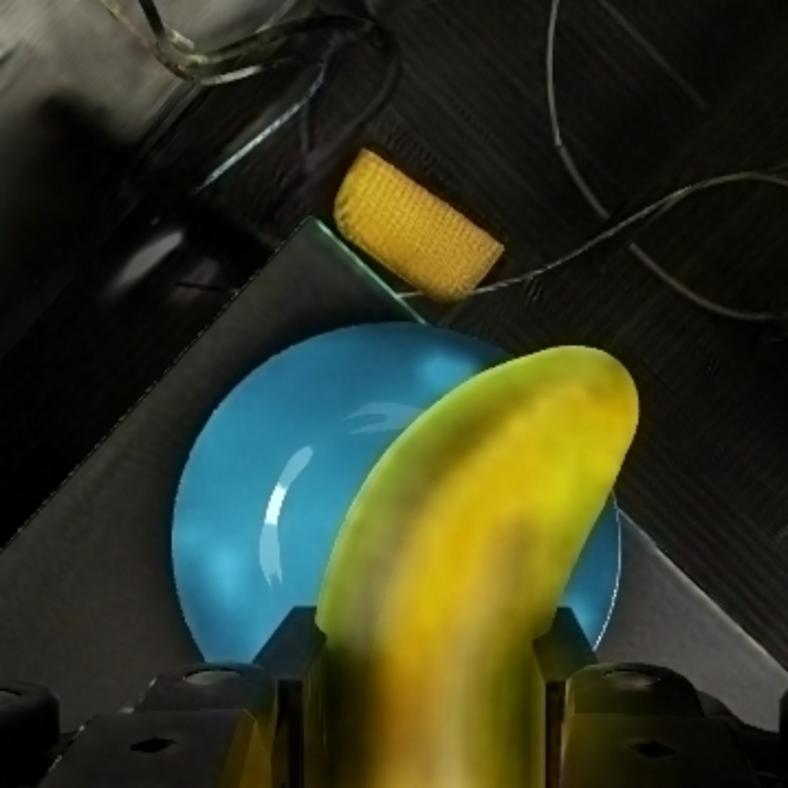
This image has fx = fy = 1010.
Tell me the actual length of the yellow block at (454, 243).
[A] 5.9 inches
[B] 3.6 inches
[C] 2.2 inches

[A] 5.9 inches

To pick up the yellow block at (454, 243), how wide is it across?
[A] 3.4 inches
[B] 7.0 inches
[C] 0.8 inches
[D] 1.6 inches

[A] 3.4 inches

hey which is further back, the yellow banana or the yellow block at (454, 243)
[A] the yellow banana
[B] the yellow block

[B] the yellow block

